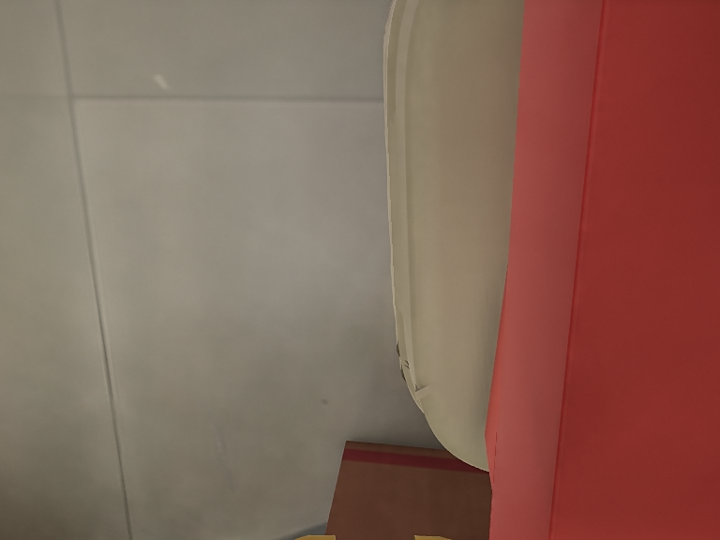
Of the surface at [697, 324] and the surface at [352, 457], the one in front from the camera's view is the surface at [697, 324].
From the viewpoint of this photo, the surface at [562, 0] is 90 millimetres away.
In this image, the depth of the surface at [469, 339] is roughly 219 millimetres.
The distance between the lens and the surface at [574, 293] is 85 millimetres.
Of the surface at [348, 496] and the surface at [397, 145], nearest the camera position is the surface at [397, 145].
The direct distance between the surface at [348, 496] and the surface at [562, 0] works out to 487 millimetres.
